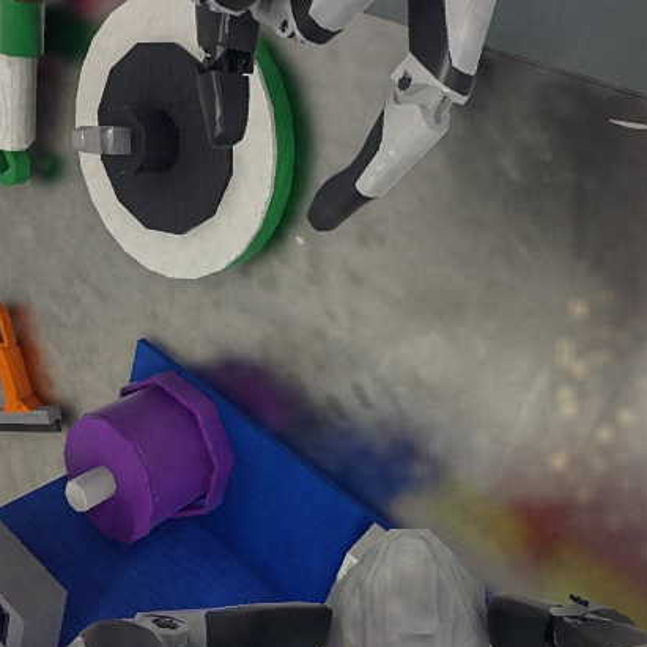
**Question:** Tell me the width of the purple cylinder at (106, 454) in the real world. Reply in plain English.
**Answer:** Looks like 4.6 centimetres.

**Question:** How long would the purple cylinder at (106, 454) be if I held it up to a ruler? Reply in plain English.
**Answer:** close to 7.0 centimetres

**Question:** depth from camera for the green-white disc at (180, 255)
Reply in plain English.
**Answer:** The camera is 30.1 centimetres from the green-white disc at (180, 255).

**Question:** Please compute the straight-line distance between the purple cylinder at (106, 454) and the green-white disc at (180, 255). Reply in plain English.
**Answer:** About 11.0 centimetres.

